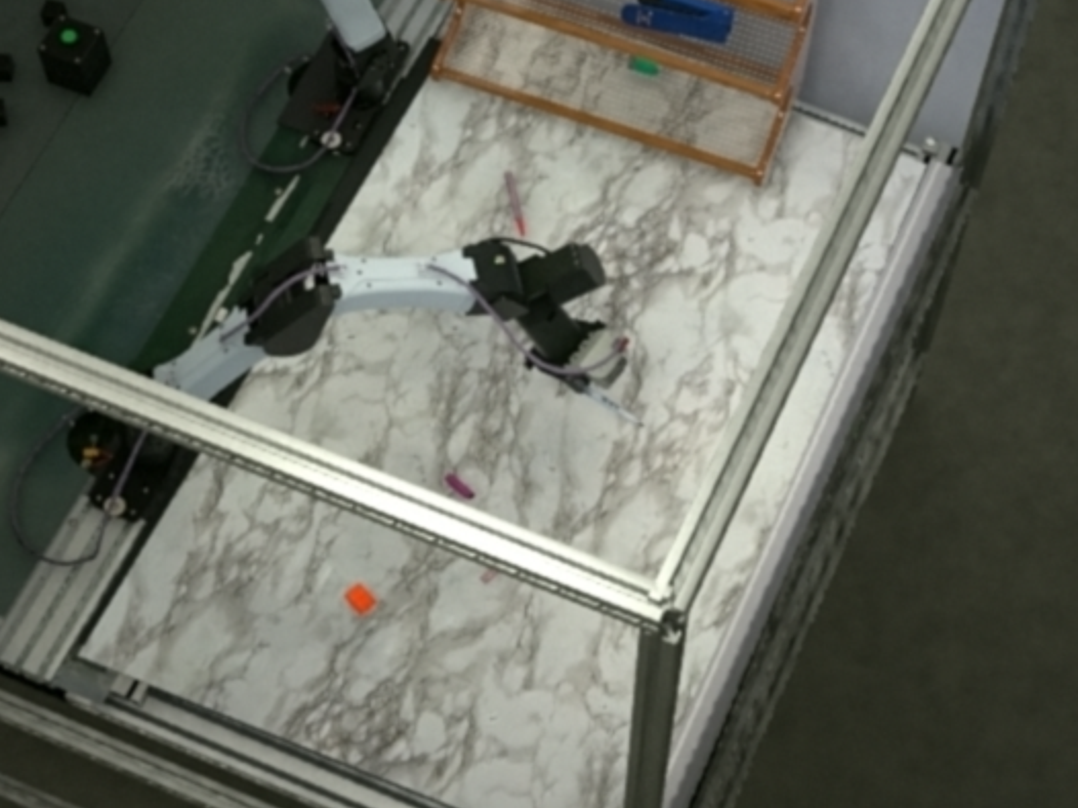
the black button box @ 85,44 width estimate: 0.10 m.
